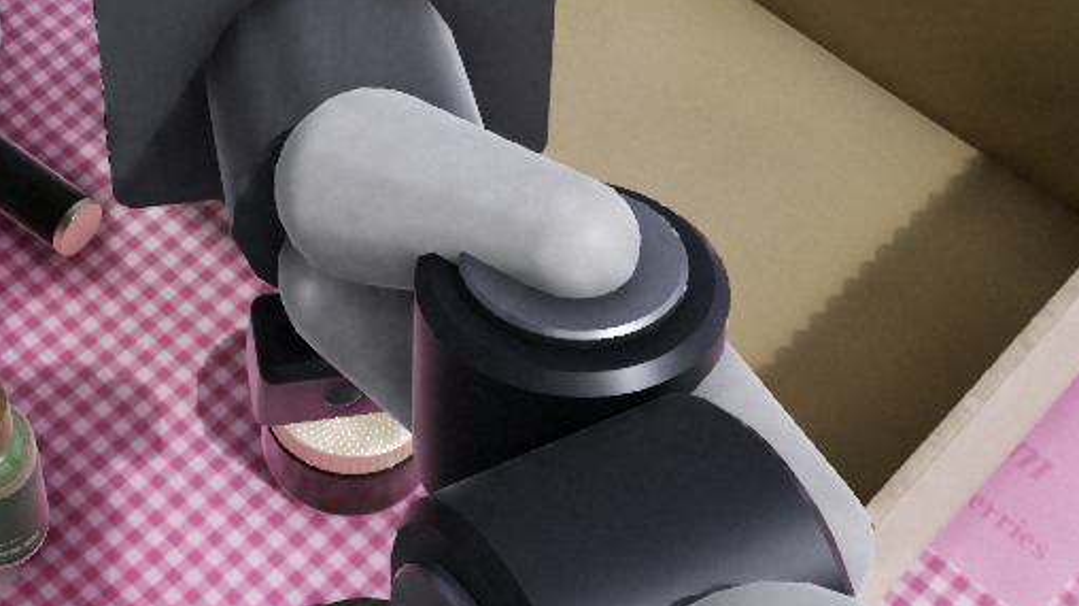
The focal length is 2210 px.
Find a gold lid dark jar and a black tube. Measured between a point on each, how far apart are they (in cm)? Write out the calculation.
Gold lid dark jar: at (309, 477), depth ≈ 66.0 cm
Black tube: at (69, 205), depth ≈ 72.3 cm
Offset across the image ≈ 10.9 cm
Depth offset = 72.3 - 66.0 = 6.3 cm
Distance = √(offset across the image² + depth offset²) = √(10.9² + 6.3²) = 12.6 cm
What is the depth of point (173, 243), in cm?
73.9
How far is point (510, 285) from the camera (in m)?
0.397
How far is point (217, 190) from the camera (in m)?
0.510
